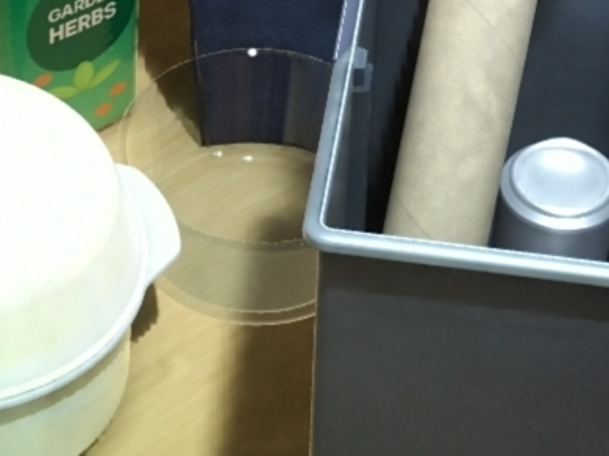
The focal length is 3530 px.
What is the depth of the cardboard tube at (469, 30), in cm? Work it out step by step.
Physical size ~ 4.6 cm
Endpoints: (425, 21), (528, 43)
Size in the image = sqrt((528 - 425)**2 + (43 - 21)**2) = 105 px
Depth = focal length * physical size / size in the image = 3530 * 4.6 / 105 = 154.6 cm
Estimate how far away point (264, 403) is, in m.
1.820
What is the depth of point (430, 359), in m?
1.471
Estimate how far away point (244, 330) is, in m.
1.856
